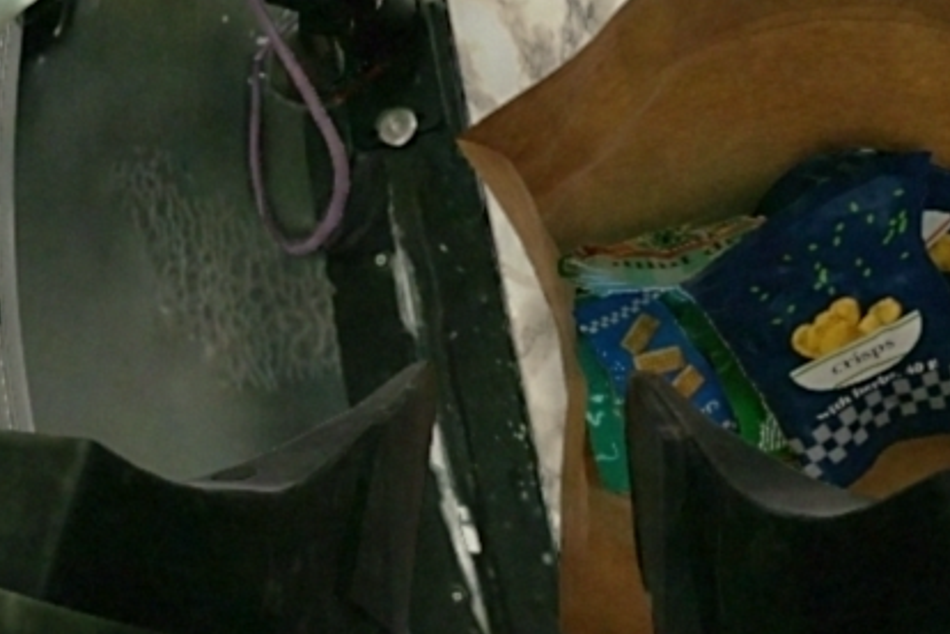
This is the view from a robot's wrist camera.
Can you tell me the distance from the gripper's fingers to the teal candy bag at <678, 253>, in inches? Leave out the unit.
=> 6.4
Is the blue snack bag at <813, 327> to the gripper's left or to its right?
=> right
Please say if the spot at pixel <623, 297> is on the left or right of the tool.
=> right
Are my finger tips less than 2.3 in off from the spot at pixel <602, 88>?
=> no
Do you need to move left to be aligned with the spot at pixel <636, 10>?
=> no
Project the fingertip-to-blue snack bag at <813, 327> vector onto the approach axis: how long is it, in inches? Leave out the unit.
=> 4.0
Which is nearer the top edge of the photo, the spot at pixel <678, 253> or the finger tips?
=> the spot at pixel <678, 253>
